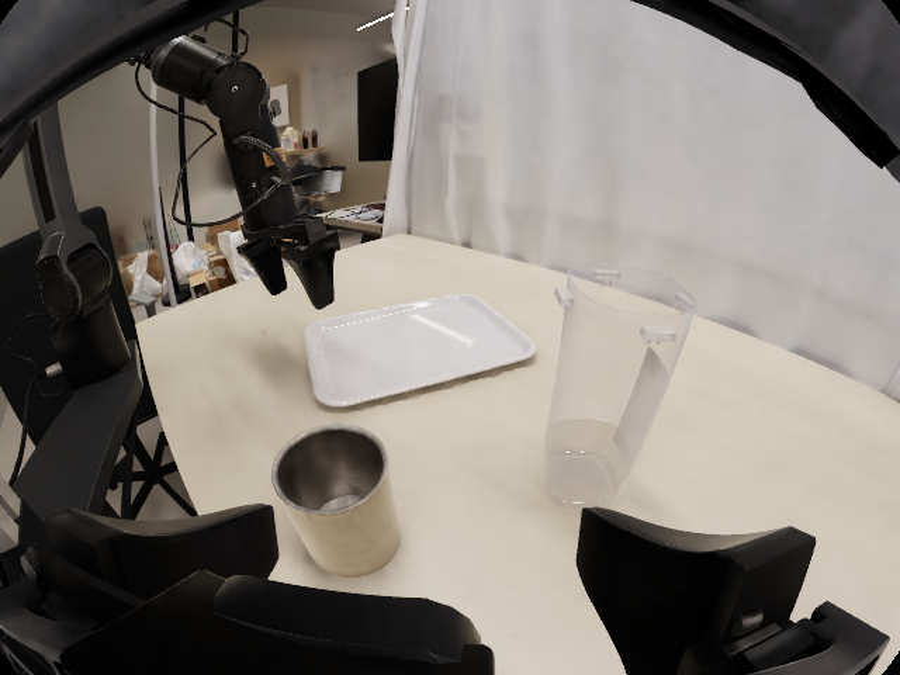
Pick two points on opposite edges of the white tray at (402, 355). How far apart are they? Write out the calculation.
True span ≈ 26.2 cm
Opposite edges: (309, 367), (515, 326)
Span in pixels = √((515 − 309)² + (367 − 326)²) = 210 px
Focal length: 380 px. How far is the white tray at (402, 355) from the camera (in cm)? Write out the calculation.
Distance from the camera = focal length × true span ÷ span in pixels = 380 × 26.2 ÷ 210 = 47.4 cm
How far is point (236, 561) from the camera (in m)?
0.080
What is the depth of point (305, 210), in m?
0.366
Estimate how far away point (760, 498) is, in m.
0.234
